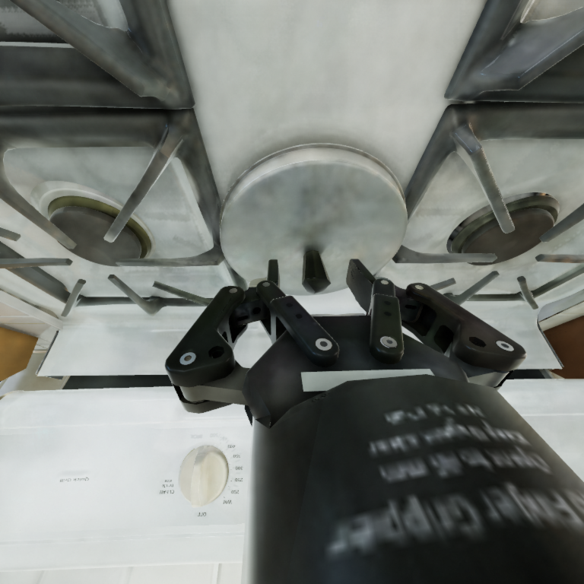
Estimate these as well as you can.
Question: For pixel x=563, y=141 and the burner grate near x=26, y=68, which is farther from the camera?
A) pixel x=563, y=141
B) the burner grate near x=26, y=68
Answer: A) pixel x=563, y=141

Question: Can you see whether pixel x=301, y=139 or pixel x=81, y=394 is farther from the camera?
A) pixel x=81, y=394
B) pixel x=301, y=139
Answer: A) pixel x=81, y=394

Question: Tell me the distance from the viewpoint to pixel x=172, y=341.
A) 33 cm
B) 10 cm
C) 58 cm
D) 19 cm
Answer: A) 33 cm

Question: Checking: how far is pixel x=254, y=185 from my camera right now?
A) 13 cm
B) 20 cm
Answer: A) 13 cm

Question: If I'm looking through this camera, how far away is pixel x=178, y=320?
A) 54 cm
B) 34 cm
C) 21 cm
Answer: B) 34 cm

Question: What's the distance from my viewpoint to pixel x=123, y=312?
A) 33 cm
B) 47 cm
C) 23 cm
D) 16 cm
Answer: A) 33 cm

Question: distance pixel x=81, y=394 and the burner grate near x=26, y=68
A) 19 cm
B) 30 cm
Answer: B) 30 cm

